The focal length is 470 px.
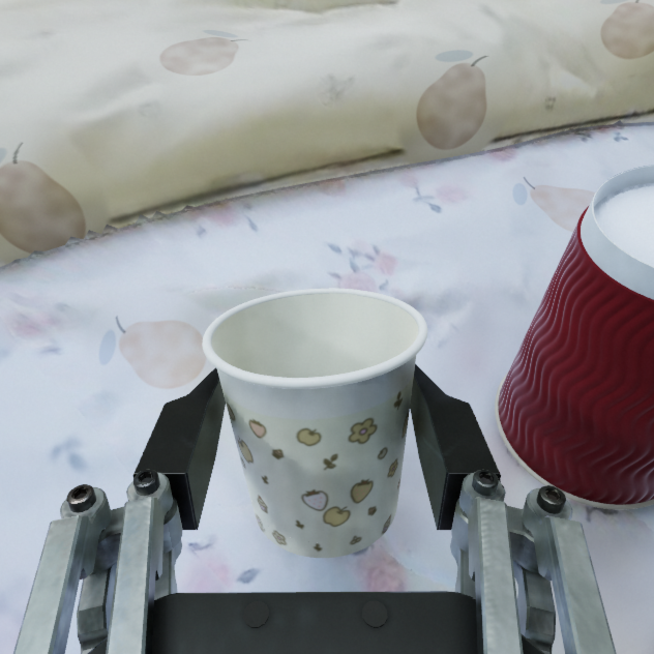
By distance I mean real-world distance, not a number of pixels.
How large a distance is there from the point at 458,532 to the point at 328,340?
0.296 feet

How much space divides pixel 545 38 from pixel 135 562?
16.54 inches

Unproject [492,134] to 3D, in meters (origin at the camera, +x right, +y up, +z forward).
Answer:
(0.123, 0.145, 0.350)

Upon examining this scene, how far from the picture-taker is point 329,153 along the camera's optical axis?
328 millimetres

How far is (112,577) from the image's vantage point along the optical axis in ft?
0.352

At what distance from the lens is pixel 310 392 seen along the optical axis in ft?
0.398

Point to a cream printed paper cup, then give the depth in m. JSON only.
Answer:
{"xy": [272, 361], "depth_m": 0.181}

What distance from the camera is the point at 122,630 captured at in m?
0.073

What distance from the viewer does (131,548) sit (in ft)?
0.278

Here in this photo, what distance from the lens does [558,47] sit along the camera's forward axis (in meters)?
0.349

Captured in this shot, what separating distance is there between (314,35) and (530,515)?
0.380m

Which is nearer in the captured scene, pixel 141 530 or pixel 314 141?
pixel 141 530

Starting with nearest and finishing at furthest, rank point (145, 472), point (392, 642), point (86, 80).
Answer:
point (392, 642)
point (145, 472)
point (86, 80)

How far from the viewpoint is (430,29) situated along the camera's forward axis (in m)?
0.356

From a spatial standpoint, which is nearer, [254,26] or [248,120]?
[248,120]

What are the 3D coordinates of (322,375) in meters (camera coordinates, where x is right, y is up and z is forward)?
(-0.002, -0.019, 0.190)

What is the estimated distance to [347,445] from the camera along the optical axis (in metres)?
0.132

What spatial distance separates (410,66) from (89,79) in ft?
0.703
